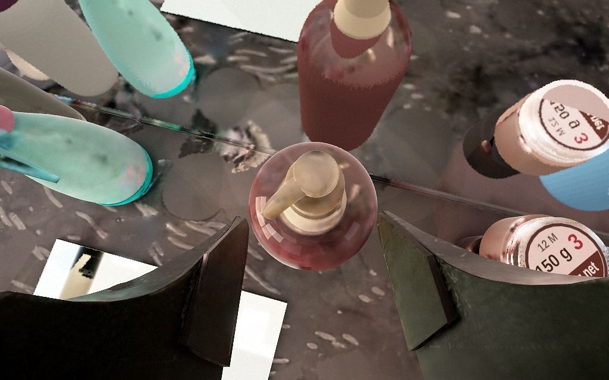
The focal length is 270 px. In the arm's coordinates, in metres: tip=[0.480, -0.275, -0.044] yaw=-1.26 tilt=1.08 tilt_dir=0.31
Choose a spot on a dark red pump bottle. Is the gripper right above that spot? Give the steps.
Dark red pump bottle: at (331, 224)
Spot straight below the gripper: (310, 217)
Error right in the picture ≈ 0.013 m
Error up in the picture ≈ -0.005 m
Picture right, in the arm's axes = (cos(yaw), sin(yaw)) = (cos(-1.26), sin(-1.26)) = (0.306, -0.952)
Picture up, in the arm's axes = (-sin(yaw), cos(yaw)) = (0.952, 0.306)
Move = error right × picture right + error up × picture up = 0.013 × (0.306, -0.952) + (-0.005) × (0.952, 0.306) = (-0.001, -0.014) m
Target = tip + move = (0.480, -0.275) + (-0.001, -0.014) = (0.479, -0.289) m
Distance to move = √((-0.001)² + (-0.014)²) = 0.014 m
Lined up (within 0.02 m)? 0.014 < 0.02, so yes
